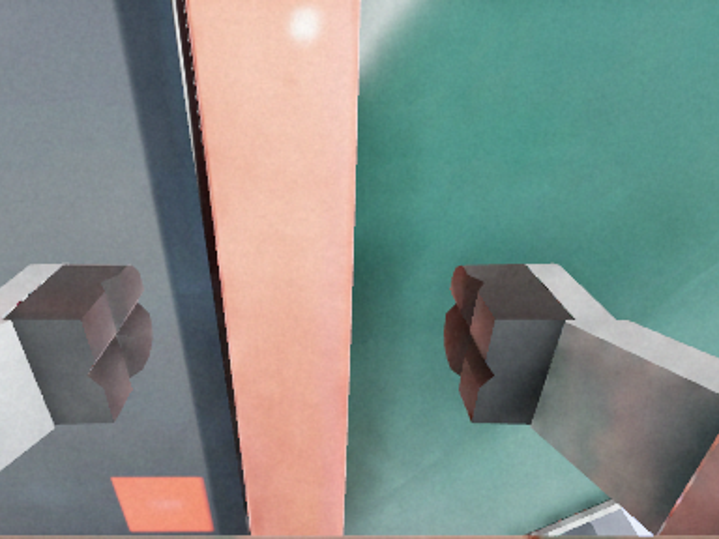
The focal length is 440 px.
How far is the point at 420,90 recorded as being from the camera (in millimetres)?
90

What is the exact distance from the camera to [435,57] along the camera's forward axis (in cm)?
8.7

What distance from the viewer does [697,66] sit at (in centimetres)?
9.3

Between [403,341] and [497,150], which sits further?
[403,341]

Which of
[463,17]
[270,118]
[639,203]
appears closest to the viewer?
[270,118]

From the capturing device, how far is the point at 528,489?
0.511 ft

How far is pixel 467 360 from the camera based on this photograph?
2.52 inches

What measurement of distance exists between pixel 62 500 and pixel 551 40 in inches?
6.57

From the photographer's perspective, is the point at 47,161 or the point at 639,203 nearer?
the point at 47,161

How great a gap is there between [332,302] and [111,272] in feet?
0.118

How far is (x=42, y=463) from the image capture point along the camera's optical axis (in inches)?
4.33

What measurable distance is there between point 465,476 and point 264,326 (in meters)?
0.107

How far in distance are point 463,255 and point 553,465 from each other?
0.088m

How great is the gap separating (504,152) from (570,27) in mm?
25

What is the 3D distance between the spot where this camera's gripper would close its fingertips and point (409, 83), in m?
0.050

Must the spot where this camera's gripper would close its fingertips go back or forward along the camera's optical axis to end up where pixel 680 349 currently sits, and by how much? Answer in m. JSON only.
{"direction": "back", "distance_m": 0.023}

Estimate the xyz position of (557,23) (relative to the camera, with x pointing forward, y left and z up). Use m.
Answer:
(0.086, -0.037, 0.047)

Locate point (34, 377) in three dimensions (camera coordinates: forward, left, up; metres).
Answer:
(0.053, 0.042, -0.014)

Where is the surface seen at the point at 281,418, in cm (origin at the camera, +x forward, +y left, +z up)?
(9.0, 1.6, -3.1)

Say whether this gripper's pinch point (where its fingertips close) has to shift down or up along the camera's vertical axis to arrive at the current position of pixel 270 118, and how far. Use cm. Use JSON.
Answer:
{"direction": "up", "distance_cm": 2.7}

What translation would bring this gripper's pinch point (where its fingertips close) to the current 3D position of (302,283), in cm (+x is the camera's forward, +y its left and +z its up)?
(0.3, 0.0, 0.2)

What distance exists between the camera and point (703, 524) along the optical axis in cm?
4.0

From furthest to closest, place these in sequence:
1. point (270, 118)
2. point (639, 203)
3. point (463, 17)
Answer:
point (639, 203), point (463, 17), point (270, 118)

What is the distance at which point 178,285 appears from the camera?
8.7 centimetres

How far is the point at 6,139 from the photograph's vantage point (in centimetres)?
7.1

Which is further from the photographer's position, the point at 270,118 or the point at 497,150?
the point at 497,150

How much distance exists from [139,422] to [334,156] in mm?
85
